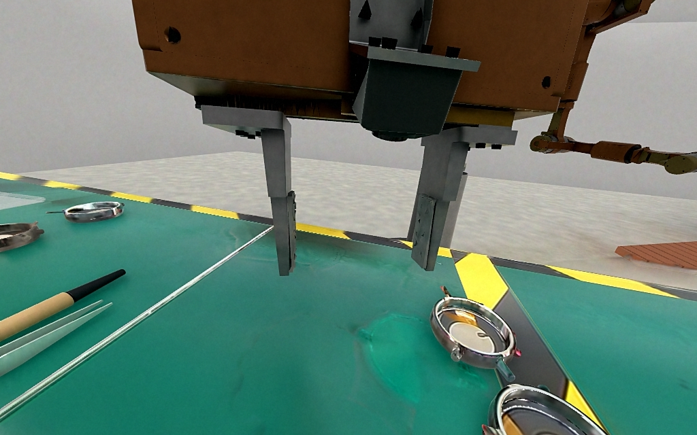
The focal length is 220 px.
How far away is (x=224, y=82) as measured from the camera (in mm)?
77

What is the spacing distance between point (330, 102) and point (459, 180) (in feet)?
0.227

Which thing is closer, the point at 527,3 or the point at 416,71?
the point at 416,71

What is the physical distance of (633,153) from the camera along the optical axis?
2.219ft

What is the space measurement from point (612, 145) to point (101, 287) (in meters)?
1.206

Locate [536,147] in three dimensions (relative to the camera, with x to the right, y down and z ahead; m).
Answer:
(0.720, -0.268, 0.856)

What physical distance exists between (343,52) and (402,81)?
0.036 metres

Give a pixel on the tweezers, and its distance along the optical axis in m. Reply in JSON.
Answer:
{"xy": [20, 348], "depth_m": 0.108}

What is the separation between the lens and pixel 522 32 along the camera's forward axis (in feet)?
0.274

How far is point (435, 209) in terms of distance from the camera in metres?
0.112

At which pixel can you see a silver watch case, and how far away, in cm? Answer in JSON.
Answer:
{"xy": [467, 321], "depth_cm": 15.0}

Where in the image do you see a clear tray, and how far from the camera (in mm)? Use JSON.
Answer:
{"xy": [7, 204], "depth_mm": 270}

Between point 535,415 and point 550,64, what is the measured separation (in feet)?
0.496

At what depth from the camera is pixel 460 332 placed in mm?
142

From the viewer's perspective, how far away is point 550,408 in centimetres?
10.4

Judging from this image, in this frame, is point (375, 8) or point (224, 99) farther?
point (224, 99)

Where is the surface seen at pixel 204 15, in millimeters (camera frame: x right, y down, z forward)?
(-44, -62, 68)

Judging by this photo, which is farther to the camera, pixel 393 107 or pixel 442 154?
pixel 442 154

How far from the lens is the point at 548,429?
0.097m

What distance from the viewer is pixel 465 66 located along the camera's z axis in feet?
0.171
